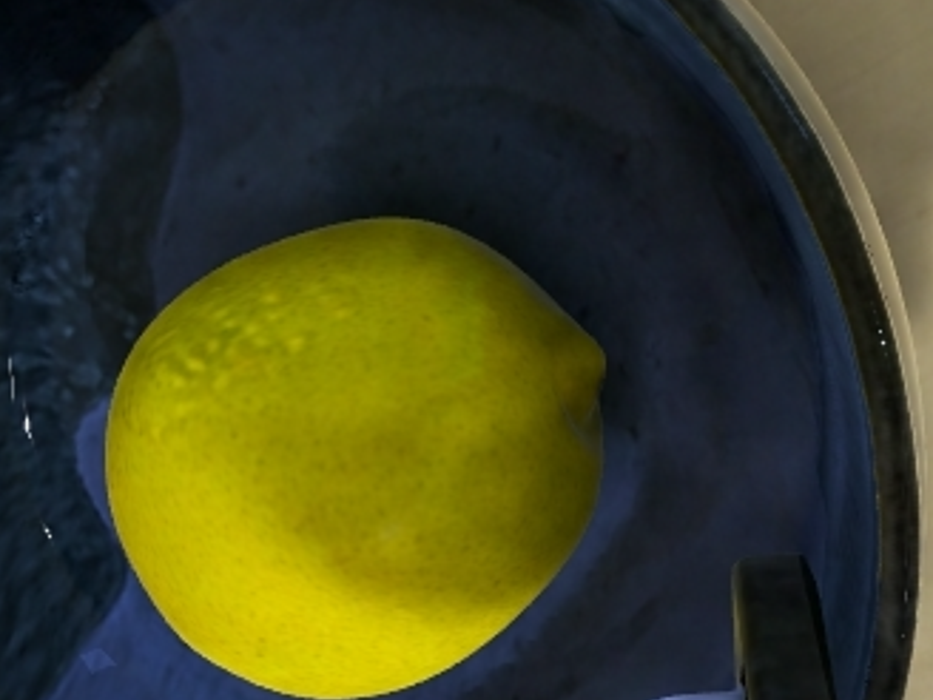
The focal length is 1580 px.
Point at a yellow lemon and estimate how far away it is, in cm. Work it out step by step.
Location: (374, 468)
Edge pixels: (173, 630), (527, 276)
Size in pixels = √((527 − 173)² + (630 − 276)²) = 501 px
Physical size ≈ 6.8 cm
Depth = focal length × physical size / size in pixels = 1580 × 6.8 / 501 = 21.4 cm
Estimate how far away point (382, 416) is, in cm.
19.9
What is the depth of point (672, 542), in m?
0.248
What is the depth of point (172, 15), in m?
0.242
